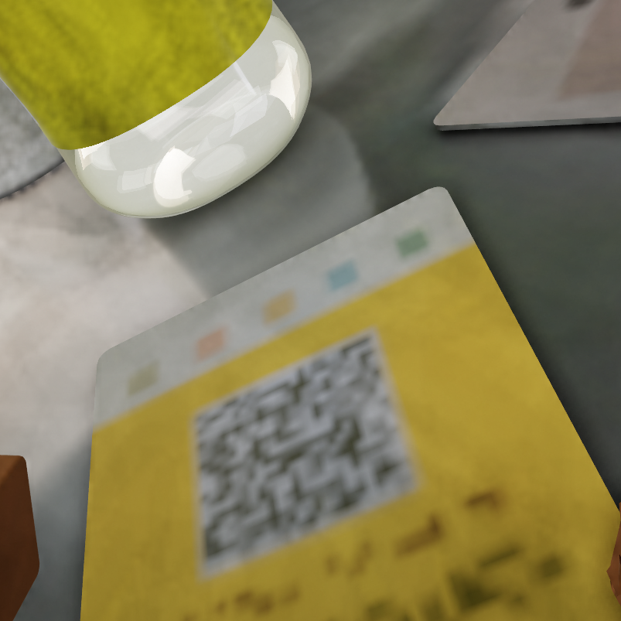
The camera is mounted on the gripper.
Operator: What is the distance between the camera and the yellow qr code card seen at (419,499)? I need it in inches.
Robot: 3.8 in
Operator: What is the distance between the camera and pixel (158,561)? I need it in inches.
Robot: 4.3 in
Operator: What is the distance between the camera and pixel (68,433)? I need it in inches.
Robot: 5.7 in
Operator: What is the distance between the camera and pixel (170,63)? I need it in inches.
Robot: 5.8 in
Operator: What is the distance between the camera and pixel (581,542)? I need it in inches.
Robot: 3.3 in
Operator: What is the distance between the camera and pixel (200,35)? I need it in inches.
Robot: 5.7 in
